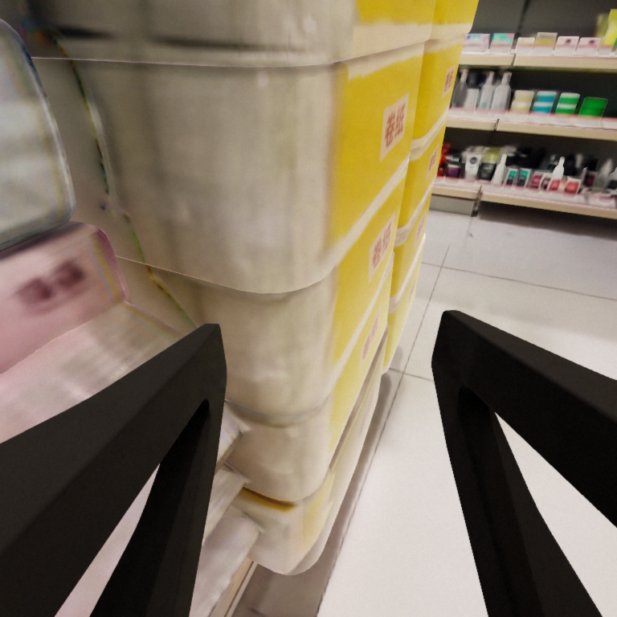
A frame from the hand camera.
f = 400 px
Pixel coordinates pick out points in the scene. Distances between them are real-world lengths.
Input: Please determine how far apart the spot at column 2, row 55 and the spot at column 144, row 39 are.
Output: 5.7 centimeters.
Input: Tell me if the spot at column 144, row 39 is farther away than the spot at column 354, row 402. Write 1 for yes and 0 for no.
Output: 0
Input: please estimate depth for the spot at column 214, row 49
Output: 17.1 centimeters.
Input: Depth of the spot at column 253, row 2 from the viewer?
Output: 15.9 centimeters.
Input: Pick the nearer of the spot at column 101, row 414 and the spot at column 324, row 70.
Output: The spot at column 101, row 414.
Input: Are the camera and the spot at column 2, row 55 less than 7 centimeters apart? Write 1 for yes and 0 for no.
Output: 0
